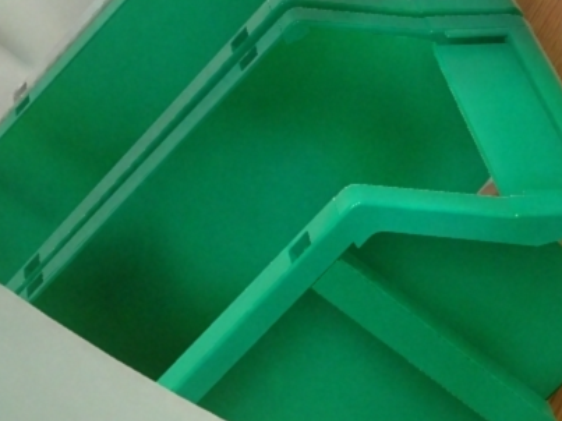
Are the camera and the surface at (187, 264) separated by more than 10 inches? yes
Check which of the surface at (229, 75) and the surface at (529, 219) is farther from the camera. the surface at (229, 75)
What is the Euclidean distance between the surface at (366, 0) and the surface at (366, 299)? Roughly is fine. 5 inches
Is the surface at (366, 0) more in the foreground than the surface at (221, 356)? no
